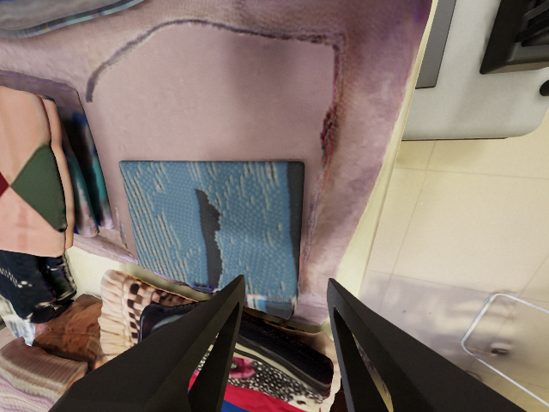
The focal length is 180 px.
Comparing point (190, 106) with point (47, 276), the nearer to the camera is point (190, 106).
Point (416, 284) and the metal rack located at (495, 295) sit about 310 mm from each other.
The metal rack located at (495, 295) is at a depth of 851 mm.
